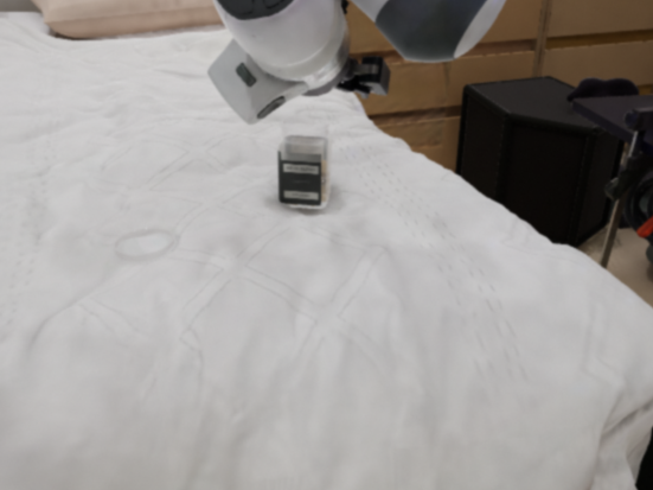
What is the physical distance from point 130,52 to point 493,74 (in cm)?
149.3

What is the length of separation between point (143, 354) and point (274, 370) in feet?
0.384

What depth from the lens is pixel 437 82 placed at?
2.405 m

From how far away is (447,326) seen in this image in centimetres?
62.8

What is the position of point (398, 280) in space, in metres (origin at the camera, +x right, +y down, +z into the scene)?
(0.076, 0.037, 0.667)

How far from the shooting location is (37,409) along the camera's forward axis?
1.729 ft

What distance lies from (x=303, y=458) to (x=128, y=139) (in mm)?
643

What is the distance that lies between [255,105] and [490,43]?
2.089 metres

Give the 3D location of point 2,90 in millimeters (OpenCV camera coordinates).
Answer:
(-618, -294, 1215)

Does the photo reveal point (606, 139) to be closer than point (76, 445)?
No

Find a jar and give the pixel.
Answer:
(308,139)

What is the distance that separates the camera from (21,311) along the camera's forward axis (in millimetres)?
593

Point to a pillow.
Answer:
(66, 8)

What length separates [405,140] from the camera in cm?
248.2

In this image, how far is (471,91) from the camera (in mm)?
2261

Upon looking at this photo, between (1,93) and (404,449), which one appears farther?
(1,93)

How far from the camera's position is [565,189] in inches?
79.51

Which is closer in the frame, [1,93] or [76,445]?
[76,445]

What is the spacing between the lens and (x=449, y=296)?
65.1 centimetres
